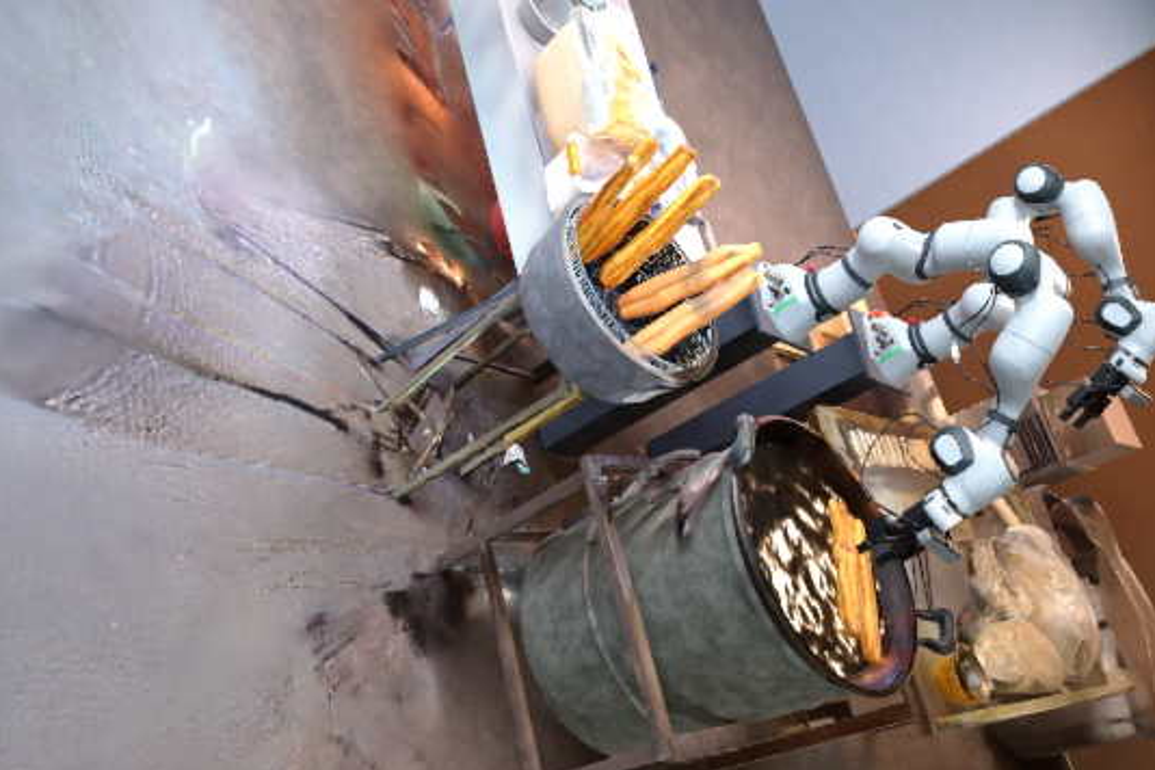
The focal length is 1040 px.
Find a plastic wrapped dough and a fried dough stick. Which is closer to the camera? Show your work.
Plastic wrapped dough: at (1056, 615), depth ≈ 293.8 cm
Fried dough stick: at (846, 548), depth ≈ 231.7 cm
Compare the depths: 231.7 < 293.8
Closer to the camera: fried dough stick
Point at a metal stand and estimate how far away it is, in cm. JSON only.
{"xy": [533, 422], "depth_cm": 261.8}
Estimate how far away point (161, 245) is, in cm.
248.4
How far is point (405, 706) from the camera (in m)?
2.387
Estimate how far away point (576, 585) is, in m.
2.303
